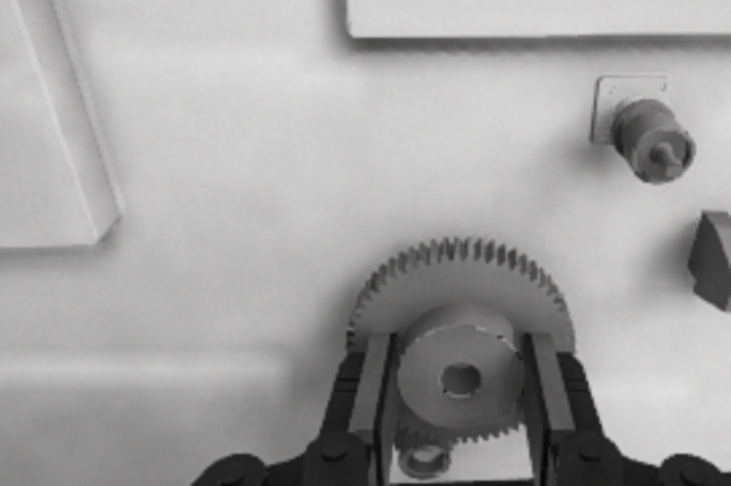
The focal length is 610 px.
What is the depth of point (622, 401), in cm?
20.2
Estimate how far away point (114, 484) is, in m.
0.212
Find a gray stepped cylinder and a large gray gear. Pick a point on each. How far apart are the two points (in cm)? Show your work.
Gray stepped cylinder: pixel (651, 146), depth ~ 12.8 cm
Large gray gear: pixel (487, 307), depth ~ 16.0 cm
Offset in the image plane ~ 5.1 cm
Depth offset = 16.0 - 12.8 = 3.2 cm
Straight-line distance = sqrt(offset in the image plane**2 + depth offset**2) = sqrt(5.1**2 + 3.2**2) = 6.0 cm
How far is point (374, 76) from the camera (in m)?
0.144
